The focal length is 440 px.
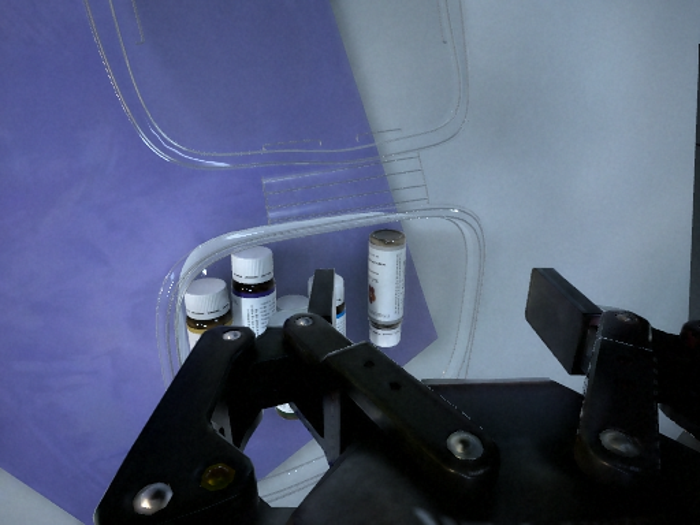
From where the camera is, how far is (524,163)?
0.347m

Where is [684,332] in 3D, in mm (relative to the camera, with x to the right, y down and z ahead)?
(87, 18, 114)

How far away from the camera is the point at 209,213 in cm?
22.8

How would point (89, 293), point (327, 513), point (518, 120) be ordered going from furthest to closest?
point (518, 120)
point (89, 293)
point (327, 513)

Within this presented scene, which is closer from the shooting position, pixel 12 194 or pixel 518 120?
pixel 12 194

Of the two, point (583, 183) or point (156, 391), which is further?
point (583, 183)

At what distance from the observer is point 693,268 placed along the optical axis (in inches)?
51.47

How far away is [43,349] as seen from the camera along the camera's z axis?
0.684 ft

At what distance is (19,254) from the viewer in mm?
191

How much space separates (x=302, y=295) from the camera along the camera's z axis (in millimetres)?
265

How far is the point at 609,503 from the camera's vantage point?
6.9 centimetres

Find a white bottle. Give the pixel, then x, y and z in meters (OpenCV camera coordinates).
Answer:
(393, 252), at (0.027, -0.006, 0.269)

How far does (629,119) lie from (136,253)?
429 mm

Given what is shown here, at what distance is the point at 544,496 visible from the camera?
7.0 centimetres

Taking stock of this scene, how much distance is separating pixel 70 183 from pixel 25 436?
0.429ft

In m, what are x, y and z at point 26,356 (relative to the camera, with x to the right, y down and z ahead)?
(-0.153, 0.044, 0.206)

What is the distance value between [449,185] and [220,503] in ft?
0.913
